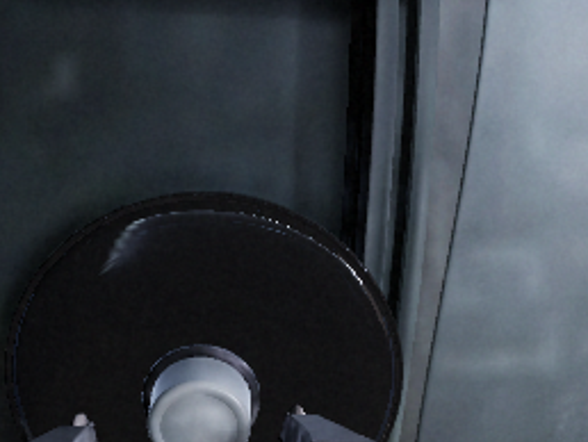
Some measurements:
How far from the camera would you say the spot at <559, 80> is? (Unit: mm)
238 mm.
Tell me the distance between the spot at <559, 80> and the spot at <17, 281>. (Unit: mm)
186 mm.
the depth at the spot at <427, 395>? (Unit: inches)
10.0 in.
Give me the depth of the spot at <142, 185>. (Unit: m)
0.206 m.
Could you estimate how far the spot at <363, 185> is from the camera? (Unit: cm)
20.9 cm.
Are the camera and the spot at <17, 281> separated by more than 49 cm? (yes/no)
No.
